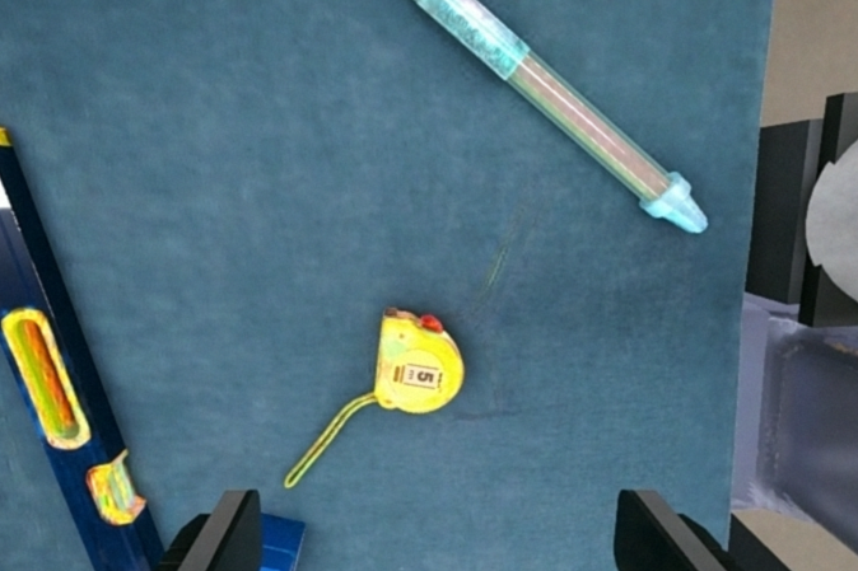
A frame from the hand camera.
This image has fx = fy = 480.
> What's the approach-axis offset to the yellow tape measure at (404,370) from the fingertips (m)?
approx. 0.226 meters
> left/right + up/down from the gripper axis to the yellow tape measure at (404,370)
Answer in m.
0.006 meters left; 0.050 meters down
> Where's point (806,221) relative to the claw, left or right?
right
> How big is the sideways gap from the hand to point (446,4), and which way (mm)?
21 millimeters right
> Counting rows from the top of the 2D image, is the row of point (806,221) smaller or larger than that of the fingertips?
smaller
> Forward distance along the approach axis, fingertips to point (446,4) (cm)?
approx. 22.9 centimeters
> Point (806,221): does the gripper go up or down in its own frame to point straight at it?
up
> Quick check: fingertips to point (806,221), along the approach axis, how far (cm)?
approx. 25.0 centimeters
